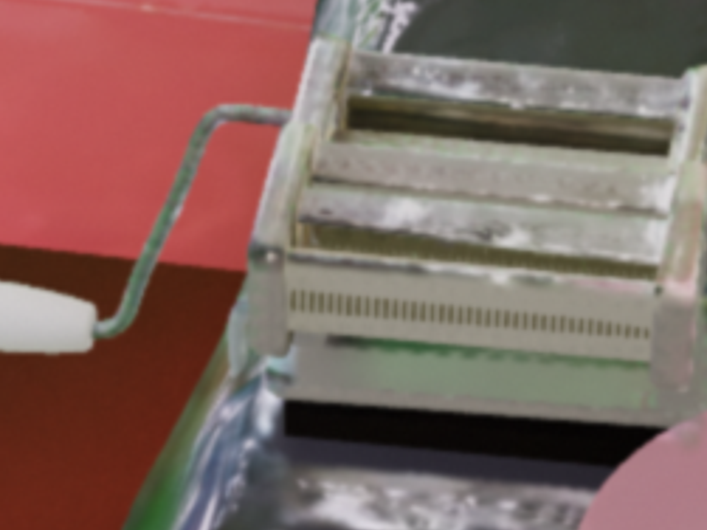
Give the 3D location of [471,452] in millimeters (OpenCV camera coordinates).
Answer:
(48, 76, 2232)

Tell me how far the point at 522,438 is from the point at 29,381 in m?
0.964

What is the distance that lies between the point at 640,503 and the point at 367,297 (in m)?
0.143

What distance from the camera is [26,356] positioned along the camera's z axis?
3170 millimetres

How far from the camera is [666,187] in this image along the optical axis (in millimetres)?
2158

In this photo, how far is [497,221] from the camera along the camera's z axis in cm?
213.3

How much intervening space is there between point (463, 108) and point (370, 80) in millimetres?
39

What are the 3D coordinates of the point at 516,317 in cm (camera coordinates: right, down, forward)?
(6.2, 2.0, 211.2)

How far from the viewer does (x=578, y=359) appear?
2.246 m

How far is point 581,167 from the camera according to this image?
216.8 cm

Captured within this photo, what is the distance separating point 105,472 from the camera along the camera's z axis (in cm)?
309.3

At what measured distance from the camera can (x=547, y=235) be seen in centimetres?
212.7

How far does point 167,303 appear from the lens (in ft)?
10.518

